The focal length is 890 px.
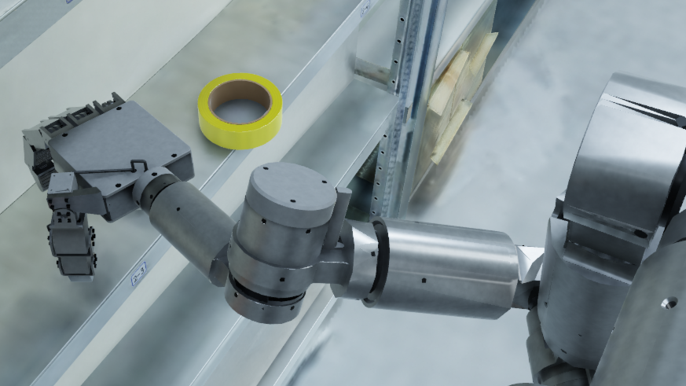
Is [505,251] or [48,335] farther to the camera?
[48,335]

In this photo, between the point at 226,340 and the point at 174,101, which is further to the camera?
the point at 226,340

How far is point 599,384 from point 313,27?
3.076 ft

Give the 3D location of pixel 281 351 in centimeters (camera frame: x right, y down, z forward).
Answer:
(-12.5, 32.1, 180.3)

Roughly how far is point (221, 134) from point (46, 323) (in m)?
0.31

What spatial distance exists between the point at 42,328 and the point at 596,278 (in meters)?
0.60

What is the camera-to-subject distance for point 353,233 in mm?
675

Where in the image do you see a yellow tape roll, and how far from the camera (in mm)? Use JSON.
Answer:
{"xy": [227, 92], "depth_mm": 1123}

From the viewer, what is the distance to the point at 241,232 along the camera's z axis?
654 mm

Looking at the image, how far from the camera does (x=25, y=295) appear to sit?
92.8cm

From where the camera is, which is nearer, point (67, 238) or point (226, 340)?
point (67, 238)

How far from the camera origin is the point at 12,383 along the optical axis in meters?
0.86

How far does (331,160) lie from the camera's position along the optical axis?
1.61 m

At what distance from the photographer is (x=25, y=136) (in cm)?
86.9

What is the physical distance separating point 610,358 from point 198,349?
40.80 inches

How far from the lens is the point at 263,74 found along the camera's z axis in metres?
1.17

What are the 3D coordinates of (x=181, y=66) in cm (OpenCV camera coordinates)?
(-21.6, -16.9, 117.3)

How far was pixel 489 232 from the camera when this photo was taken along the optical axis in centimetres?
72.1
